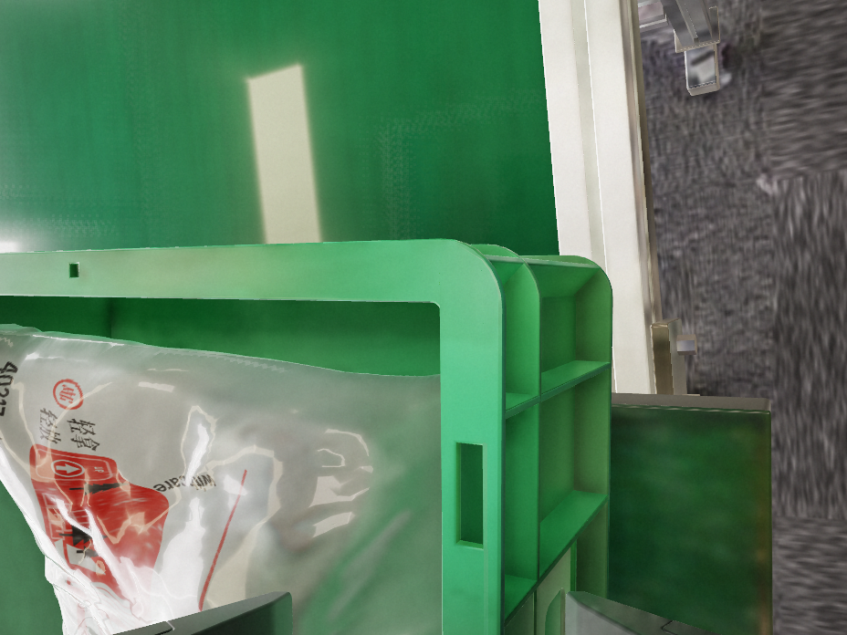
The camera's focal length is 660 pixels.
Along its own axes, the gripper should go toward the spot at pixel (569,446) by 47 millimeters to the right and 7 millimeters up.
For the fingers to line up with the spot at pixel (760,458), the hand should shift 126 millimeters to the right.
The off-center distance of the spot at pixel (691,511) from the gripper centerline is 103 millimeters to the right.
